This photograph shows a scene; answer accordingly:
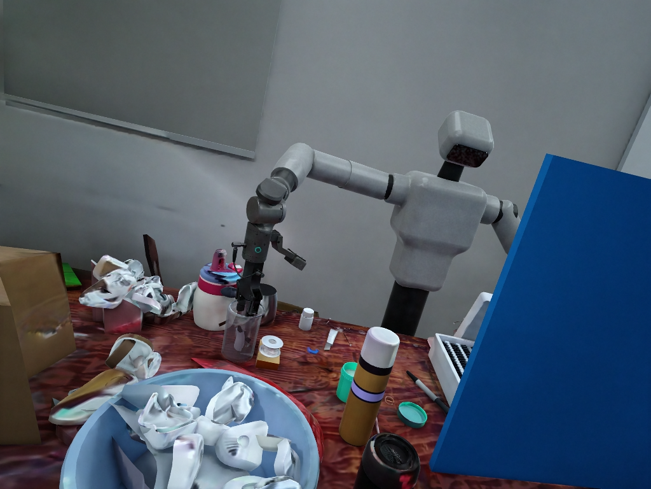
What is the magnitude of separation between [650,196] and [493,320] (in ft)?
1.008

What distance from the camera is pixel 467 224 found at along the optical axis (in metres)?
1.229

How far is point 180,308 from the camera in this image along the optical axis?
39.98 inches

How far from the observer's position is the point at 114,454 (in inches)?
22.80

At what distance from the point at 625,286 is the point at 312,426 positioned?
1.976 feet

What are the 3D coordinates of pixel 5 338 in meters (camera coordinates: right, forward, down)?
(-0.454, 0.539, 0.133)

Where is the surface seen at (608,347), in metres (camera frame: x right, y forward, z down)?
(0.508, 0.683, 0.185)

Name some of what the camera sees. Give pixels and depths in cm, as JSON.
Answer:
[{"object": "yellow spray can", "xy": [367, 396], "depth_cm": 72.1}, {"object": "green lid", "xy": [415, 417], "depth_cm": 87.0}, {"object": "crumpled white scraps", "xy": [171, 449], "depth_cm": 52.5}]

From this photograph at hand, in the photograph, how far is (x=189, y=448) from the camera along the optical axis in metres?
0.498

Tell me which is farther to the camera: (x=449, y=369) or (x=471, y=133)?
(x=471, y=133)

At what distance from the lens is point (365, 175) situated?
1173 mm

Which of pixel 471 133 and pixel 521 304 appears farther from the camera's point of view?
pixel 471 133

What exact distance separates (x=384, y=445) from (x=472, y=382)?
0.205 m

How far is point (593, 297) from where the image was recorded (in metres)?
0.645

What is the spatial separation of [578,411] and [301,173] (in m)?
0.787

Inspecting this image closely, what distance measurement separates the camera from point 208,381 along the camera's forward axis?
700mm

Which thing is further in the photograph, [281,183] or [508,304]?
[281,183]

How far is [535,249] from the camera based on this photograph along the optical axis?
607mm
